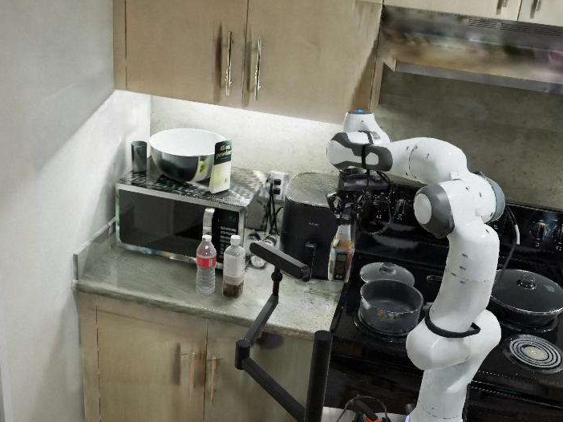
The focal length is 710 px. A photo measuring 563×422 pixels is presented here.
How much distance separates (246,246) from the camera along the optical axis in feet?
8.105

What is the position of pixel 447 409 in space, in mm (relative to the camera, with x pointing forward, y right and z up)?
(1694, 397, -475)

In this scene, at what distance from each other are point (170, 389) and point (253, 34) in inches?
49.67

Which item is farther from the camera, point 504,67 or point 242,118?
point 242,118

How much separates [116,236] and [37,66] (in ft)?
2.570

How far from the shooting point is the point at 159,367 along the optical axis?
248.3 cm

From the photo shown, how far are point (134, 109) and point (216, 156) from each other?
43.0cm

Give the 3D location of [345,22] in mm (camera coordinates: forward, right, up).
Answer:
(2115, 191, 565)

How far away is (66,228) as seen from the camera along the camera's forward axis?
2.272 m

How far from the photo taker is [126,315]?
242.7 cm

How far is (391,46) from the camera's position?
2.031 m

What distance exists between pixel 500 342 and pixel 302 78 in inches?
40.17

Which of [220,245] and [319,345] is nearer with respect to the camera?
[319,345]

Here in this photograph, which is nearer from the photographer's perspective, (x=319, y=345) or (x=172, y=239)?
(x=319, y=345)

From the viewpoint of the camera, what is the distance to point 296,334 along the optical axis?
7.319 ft

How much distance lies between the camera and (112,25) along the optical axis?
229.6cm

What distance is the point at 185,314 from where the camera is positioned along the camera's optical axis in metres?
2.363
